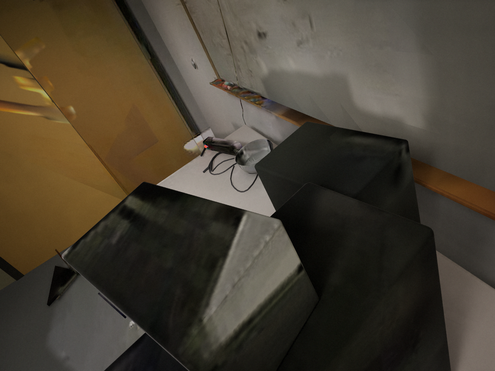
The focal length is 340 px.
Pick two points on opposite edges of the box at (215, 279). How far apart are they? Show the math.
Physical size ~ 25.0 cm
Endpoints: (124, 198), (291, 346)
Size in pixels = sqrt((291 - 124)**2 + (346 - 198)**2) = 223 px
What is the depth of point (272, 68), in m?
1.13
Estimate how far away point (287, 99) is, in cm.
115.9
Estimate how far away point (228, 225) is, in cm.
30.6
